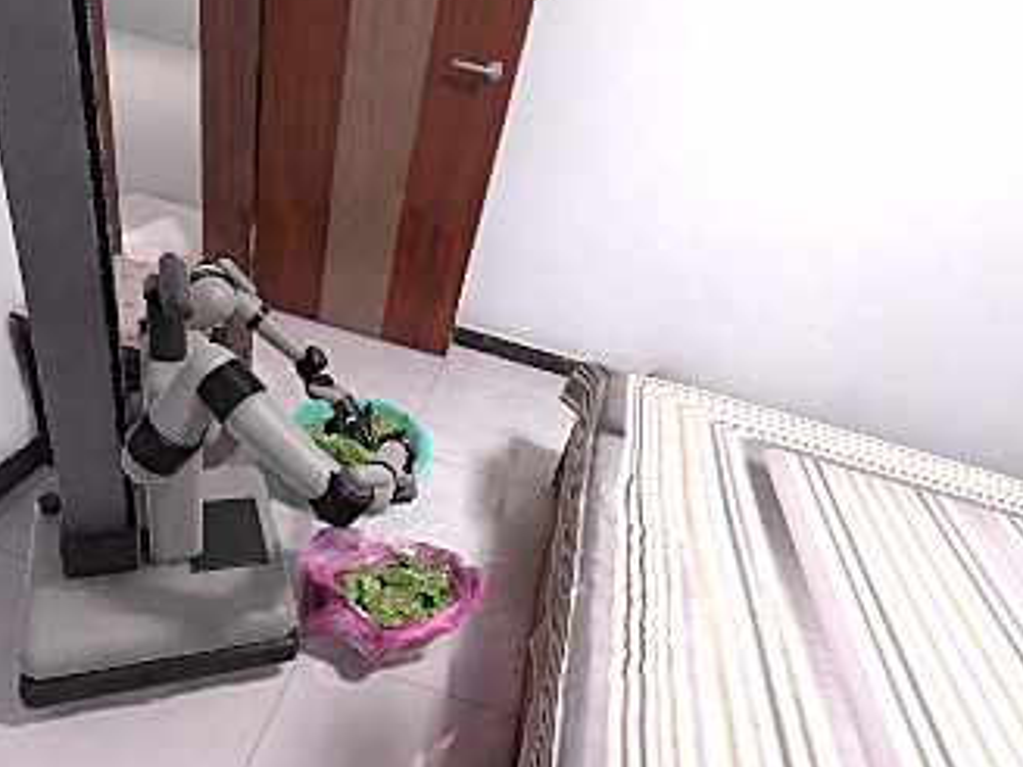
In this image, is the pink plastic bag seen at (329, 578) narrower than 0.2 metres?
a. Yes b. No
b. No

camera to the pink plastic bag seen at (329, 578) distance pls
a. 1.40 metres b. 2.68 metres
a. 1.40 metres

